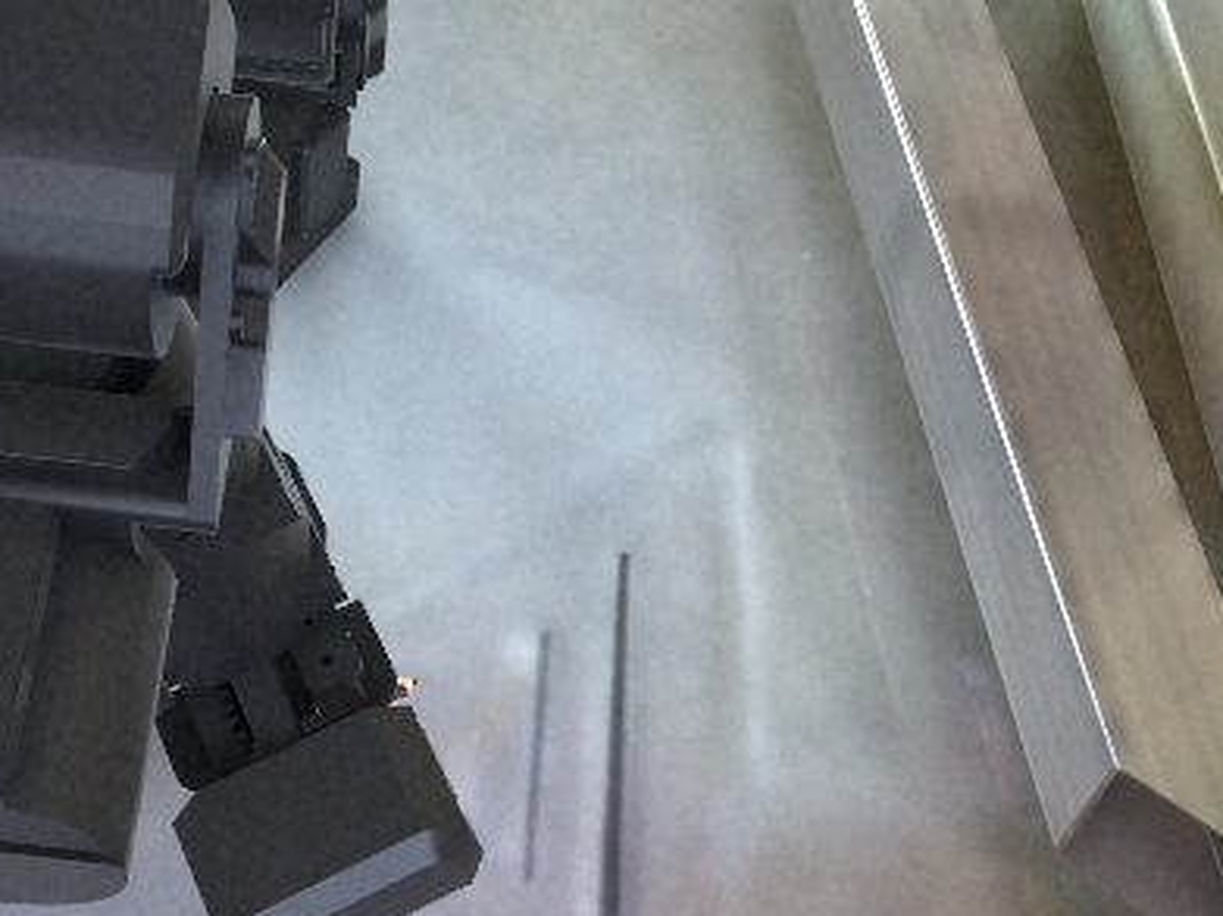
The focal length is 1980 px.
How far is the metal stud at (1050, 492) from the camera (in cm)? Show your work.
Real size ≈ 6.3 cm
Edge pixels: (957, 530), (1162, 449)
Apparent size = √((1162 - 957)² + (530 - 449)²) = 220 px
Distance = focal length · real size / apparent size = 1980 · 6.3 / 220 = 56.7 cm
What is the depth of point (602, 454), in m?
0.667
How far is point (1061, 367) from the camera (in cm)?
58.1
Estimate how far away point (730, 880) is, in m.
0.581
